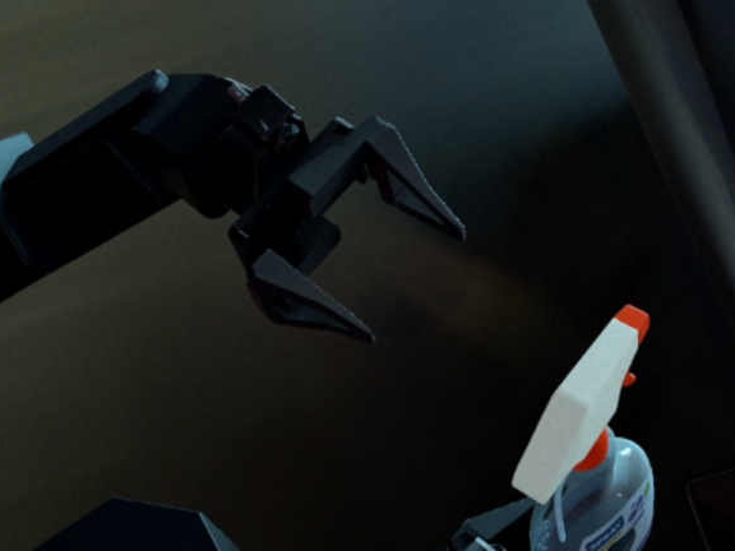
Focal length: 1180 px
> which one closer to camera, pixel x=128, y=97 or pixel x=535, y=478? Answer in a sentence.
For pixel x=128, y=97 versus pixel x=535, y=478, closer to the camera is pixel x=535, y=478.
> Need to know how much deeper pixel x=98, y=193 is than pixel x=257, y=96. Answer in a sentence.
The distance from the camera to pixel x=98, y=193 exceeds that to pixel x=257, y=96 by 175 mm.
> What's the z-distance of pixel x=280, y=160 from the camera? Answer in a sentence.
The picture puts pixel x=280, y=160 at a depth of 698 mm.
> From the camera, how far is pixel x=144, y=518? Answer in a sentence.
Looking through the camera, pixel x=144, y=518 is about 1026 mm away.
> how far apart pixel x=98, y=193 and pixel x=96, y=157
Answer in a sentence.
Between pixel x=98, y=193 and pixel x=96, y=157, the distance is 30 mm.
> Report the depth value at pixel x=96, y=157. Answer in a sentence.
The z-distance from the camera to pixel x=96, y=157 is 802 mm.
